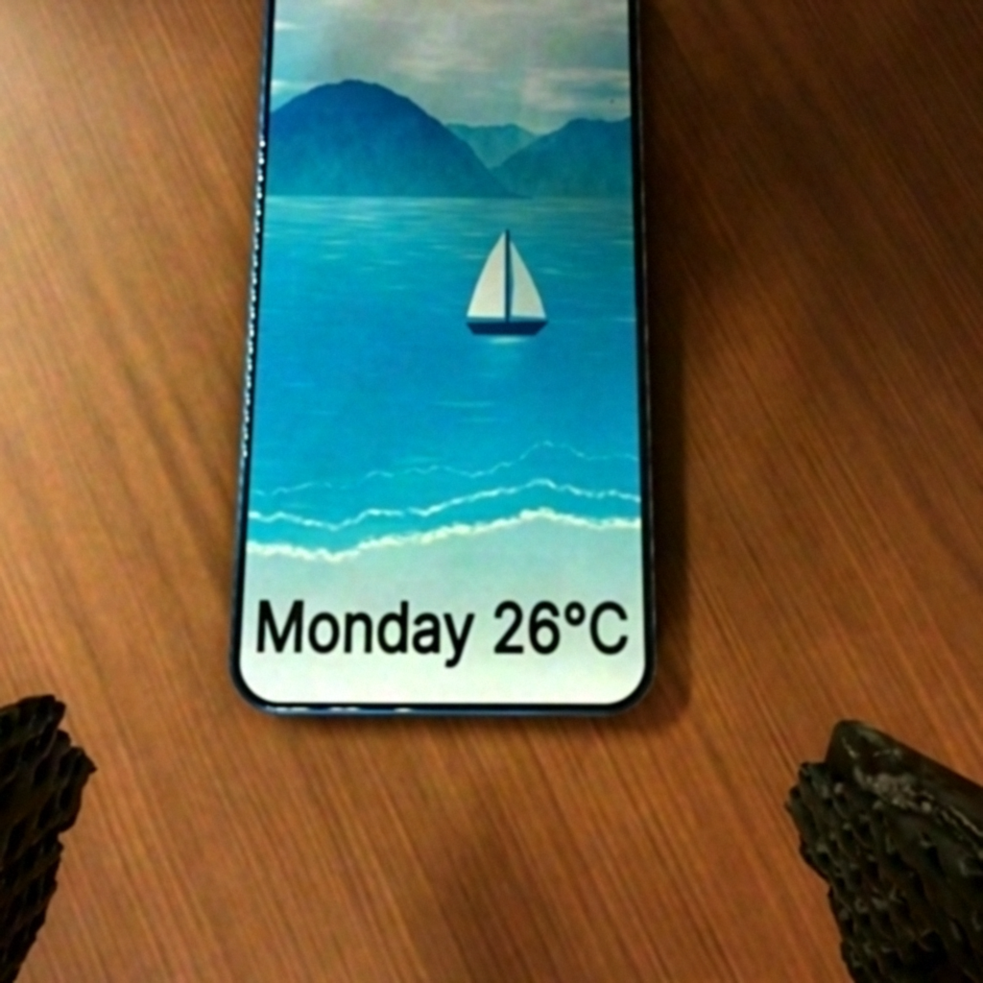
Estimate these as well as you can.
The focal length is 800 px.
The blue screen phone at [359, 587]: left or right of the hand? Left
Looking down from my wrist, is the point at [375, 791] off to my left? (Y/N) Y
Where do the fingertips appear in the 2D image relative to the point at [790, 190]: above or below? Below
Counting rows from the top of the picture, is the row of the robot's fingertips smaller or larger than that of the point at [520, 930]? Smaller
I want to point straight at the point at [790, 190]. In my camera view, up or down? Up
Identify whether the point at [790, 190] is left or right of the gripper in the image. Right
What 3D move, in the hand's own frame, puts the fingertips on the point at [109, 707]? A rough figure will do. 6 cm left; 3 cm down; 4 cm forward
